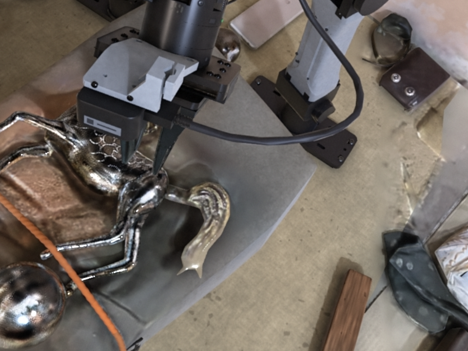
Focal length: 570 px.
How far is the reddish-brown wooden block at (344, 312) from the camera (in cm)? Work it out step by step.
True span: about 4.4 cm
Endpoints: (332, 308), (362, 318)
Apparent span = sqrt((362 - 332)^2 + (318 - 308)^2) = 32 px
Distance = focal length * true span / apparent span = 570 * 4.4 / 32 = 78.4 cm
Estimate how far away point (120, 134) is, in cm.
36.5
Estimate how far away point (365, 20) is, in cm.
110.9
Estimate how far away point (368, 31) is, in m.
1.096
